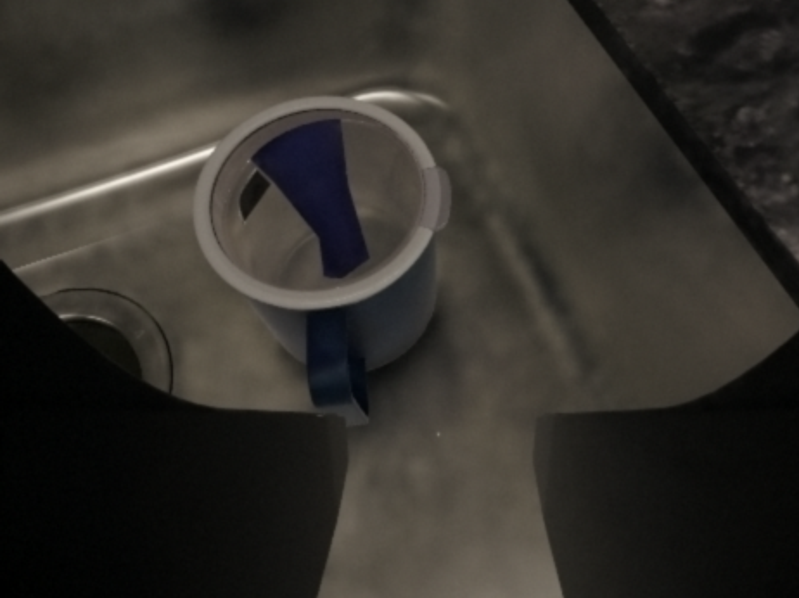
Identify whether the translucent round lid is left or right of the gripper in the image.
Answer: left
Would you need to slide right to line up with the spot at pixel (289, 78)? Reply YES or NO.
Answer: NO
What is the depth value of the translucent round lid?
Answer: ~224 millimetres
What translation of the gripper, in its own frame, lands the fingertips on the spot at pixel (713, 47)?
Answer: 91 millimetres right, then 61 millimetres up, then 114 millimetres forward
